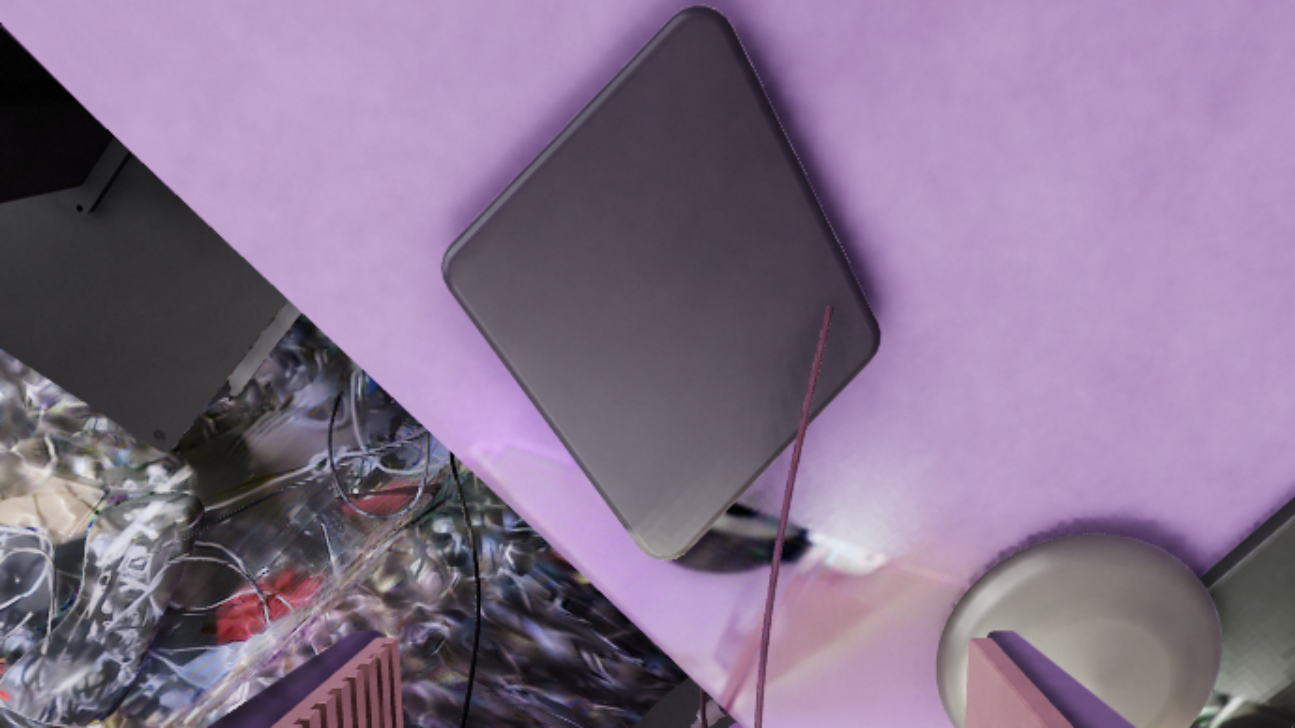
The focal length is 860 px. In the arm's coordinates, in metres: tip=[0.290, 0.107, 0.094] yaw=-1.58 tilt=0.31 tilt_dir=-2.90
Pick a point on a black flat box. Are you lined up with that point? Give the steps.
Black flat box: at (648, 205)
Where the gripper would land: (673, 462)
Offset right in the picture ≈ -0.005 m
Offset up in the picture ≈ 0.060 m
Picture right, in the arm's axes = (cos(yaw), sin(yaw)) = (cos(-1.58), sin(-1.58)) = (-0.009, -1.000)
Picture up, in the arm's axes = (-sin(yaw), cos(yaw)) = (1.000, -0.009)
Move = offset right × picture right + offset up × picture up = -0.005 × (-0.009, -1.000) + 0.060 × (1.000, -0.009) = (0.060, 0.004) m
New position = tip + move = (0.290, 0.107) + (0.060, 0.004) = (0.350, 0.111) m
Length of the move = √(0.060² + 0.004²) = 0.060 m
Lined up (within 0.02 m)? 0.060 ≥ 0.02, so no
